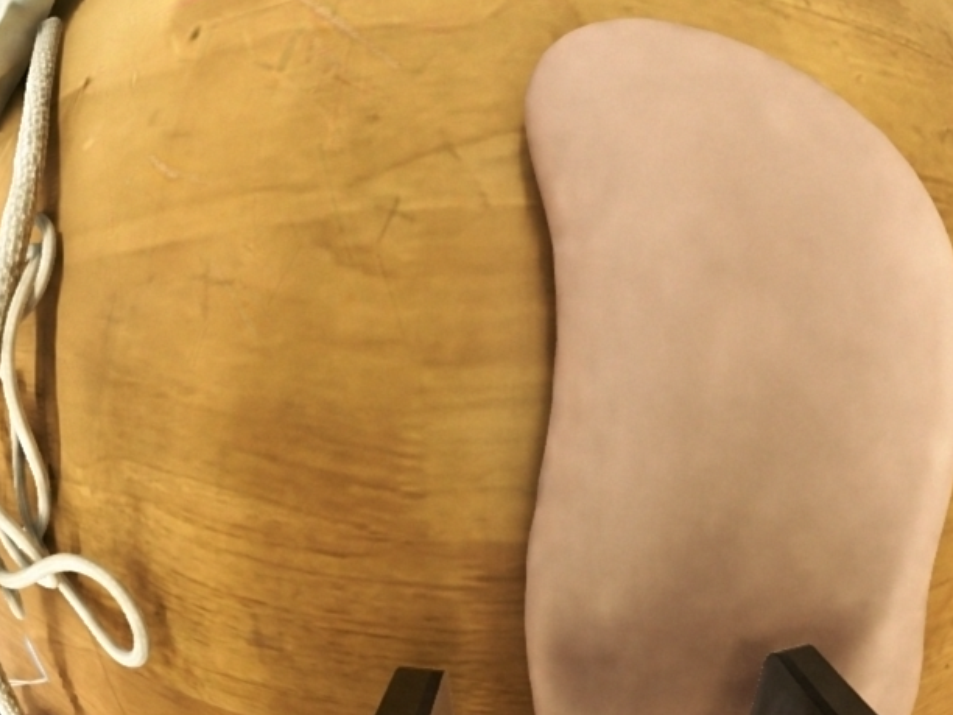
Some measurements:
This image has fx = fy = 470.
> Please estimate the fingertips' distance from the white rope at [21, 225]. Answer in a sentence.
The white rope at [21, 225] sits 20.9 cm from the gripper's fingertips.
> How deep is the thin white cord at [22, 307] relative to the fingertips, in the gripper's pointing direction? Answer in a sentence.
The forward offset of the thin white cord at [22, 307] from the gripper's fingertips along the approach axis is 2.2 cm.
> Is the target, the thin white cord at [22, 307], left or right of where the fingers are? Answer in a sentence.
Aligning the TCP with the thin white cord at [22, 307] requires a shift to the left.
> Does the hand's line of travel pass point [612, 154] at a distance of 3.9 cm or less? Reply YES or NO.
NO
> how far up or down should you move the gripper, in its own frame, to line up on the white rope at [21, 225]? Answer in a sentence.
For the arm to point straight at the white rope at [21, 225], its up/down shift in the gripper frame is 10.0 cm up.
